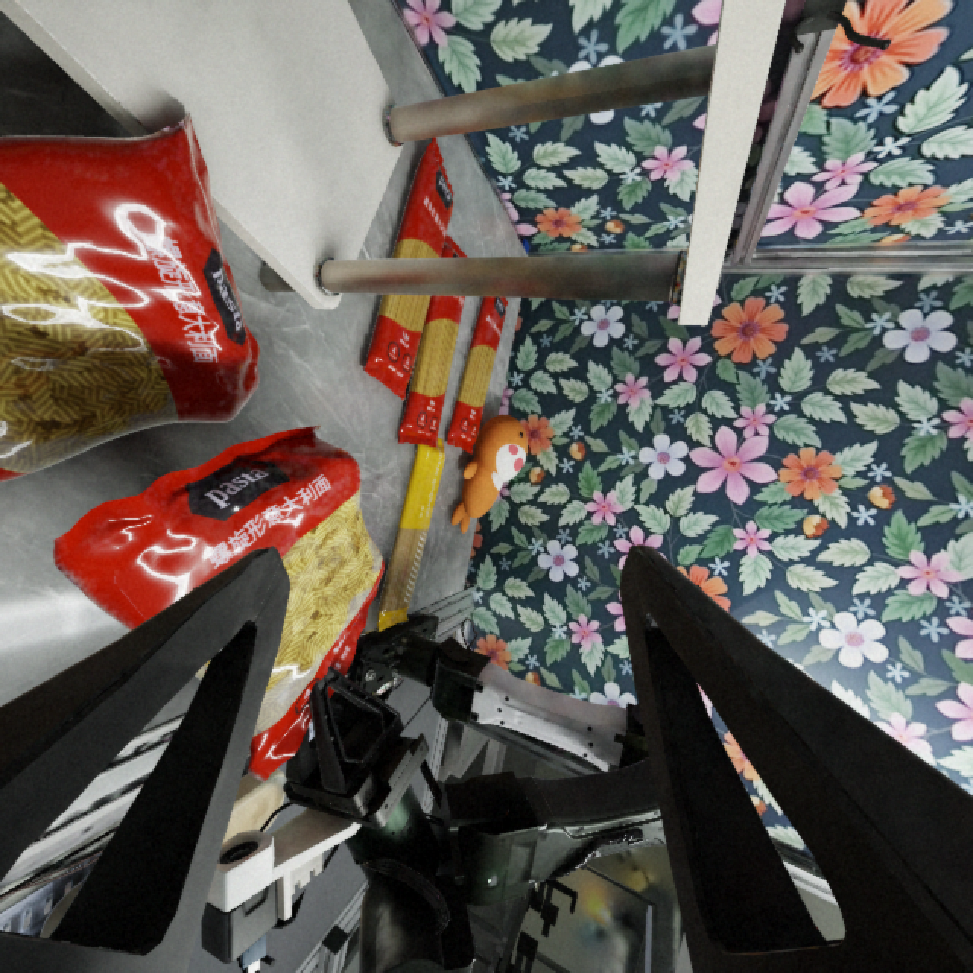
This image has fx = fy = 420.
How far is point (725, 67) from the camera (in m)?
0.125
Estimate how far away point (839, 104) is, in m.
0.468
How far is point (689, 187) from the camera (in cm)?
63.8
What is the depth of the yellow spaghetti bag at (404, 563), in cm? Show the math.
Physical span ~ 27.7 cm
Edges: (390, 626), (431, 447)
Span in pixels = sqrt((431 - 390)**2 + (626 - 447)**2) = 184 px
Distance = focal length * physical span / span in pixels = 420 * 27.7 / 184 = 63.2 cm
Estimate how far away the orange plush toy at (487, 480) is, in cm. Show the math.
Physical span ~ 20.1 cm
Edges: (473, 518), (513, 418)
Span in pixels = sqrt((513 - 473)**2 + (518 - 418)**2) = 108 px
Distance = focal length * physical span / span in pixels = 420 * 20.1 / 108 = 78.2 cm
